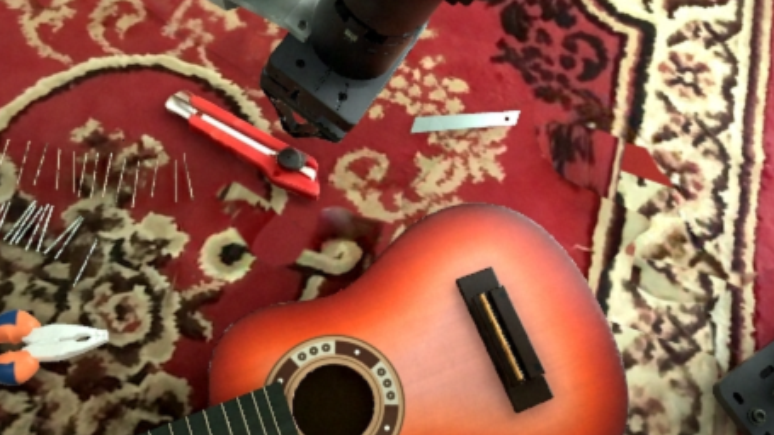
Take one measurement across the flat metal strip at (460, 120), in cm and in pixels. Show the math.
Real size ≈ 9.6 cm
Opposite edges: (413, 125), (518, 116)
Apparent size = √((518 − 413)² + (125 − 116)²) = 105 px
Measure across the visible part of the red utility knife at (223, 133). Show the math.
Real size ≈ 14.4 cm
Opposite edges: (165, 102), (317, 184)
Apparent size = √((317 − 165)² + (184 − 102)²) = 173 px
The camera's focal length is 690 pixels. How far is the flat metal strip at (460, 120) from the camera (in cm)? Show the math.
Depth = focal length × real size / apparent size = 690 × 9.6 / 105 = 63.1 cm
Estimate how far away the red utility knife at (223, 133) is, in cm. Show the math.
Depth = focal length × real size / apparent size = 690 × 14.4 / 173 = 57.4 cm
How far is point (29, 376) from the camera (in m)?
0.461
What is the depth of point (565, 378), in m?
0.451
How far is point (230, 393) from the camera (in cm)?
41.7
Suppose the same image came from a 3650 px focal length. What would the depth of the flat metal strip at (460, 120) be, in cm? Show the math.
Depth = focal length × real size / apparent size = 3650 × 9.6 / 105 = 333.7 cm
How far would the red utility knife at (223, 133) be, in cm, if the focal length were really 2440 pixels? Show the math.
Depth = focal length × real size / apparent size = 2440 × 14.4 / 173 = 203.1 cm
